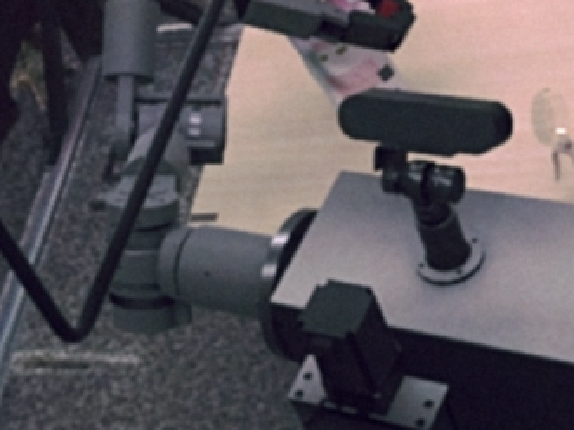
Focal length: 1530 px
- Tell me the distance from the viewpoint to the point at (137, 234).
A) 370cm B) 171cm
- B
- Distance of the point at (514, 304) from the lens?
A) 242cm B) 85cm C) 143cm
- C
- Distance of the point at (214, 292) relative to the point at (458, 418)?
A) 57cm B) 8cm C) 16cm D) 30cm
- D
